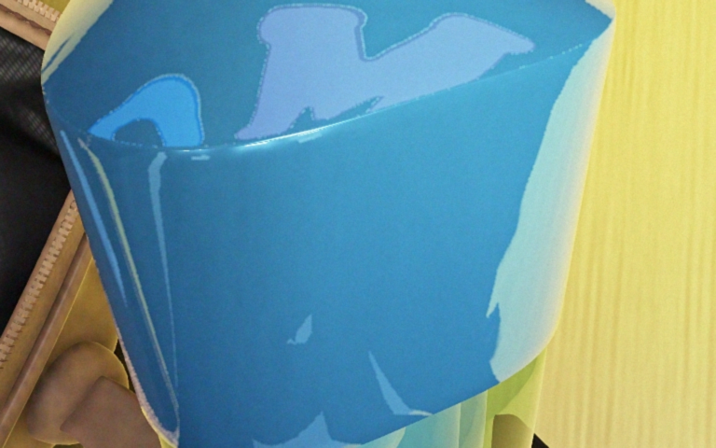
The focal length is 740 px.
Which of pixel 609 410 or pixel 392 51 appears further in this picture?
pixel 609 410

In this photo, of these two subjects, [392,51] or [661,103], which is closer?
[392,51]

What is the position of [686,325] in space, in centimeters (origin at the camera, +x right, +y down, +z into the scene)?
(11.3, 3.5, 25.6)

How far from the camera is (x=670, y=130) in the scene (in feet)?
0.882

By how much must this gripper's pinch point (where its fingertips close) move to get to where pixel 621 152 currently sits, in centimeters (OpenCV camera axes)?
(9.4, -5.8, 16.1)

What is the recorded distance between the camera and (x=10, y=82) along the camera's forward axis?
239 millimetres

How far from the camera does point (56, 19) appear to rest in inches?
7.96

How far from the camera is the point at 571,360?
0.836 feet

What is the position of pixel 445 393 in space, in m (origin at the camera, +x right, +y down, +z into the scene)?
(0.007, 0.013, 0.056)

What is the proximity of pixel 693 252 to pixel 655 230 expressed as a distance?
0.58 inches

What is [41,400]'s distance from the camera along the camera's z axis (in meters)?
0.207

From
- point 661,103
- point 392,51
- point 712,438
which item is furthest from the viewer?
point 661,103

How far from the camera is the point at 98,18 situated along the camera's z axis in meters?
0.046

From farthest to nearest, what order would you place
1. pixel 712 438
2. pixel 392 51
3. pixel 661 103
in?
pixel 661 103 → pixel 712 438 → pixel 392 51

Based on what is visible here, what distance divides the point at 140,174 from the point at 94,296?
201mm

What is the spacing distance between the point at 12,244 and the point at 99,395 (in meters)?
0.076

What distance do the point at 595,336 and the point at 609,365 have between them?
1.1 cm

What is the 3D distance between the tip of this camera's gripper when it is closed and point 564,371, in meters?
0.164

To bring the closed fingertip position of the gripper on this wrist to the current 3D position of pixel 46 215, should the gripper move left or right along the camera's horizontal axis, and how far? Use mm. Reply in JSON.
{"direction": "left", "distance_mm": 109}

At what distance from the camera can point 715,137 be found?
26.8 centimetres

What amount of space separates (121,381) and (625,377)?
165 millimetres

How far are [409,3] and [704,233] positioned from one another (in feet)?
0.819

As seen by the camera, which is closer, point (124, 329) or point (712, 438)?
point (124, 329)

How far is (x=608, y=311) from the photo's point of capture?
0.845 feet

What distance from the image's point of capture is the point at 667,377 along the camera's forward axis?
0.831ft

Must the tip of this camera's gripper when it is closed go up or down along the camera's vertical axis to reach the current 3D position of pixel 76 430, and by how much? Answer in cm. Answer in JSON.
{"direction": "down", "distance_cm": 2.6}

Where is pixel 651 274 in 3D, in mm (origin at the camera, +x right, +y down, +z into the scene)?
(102, 18, 260)
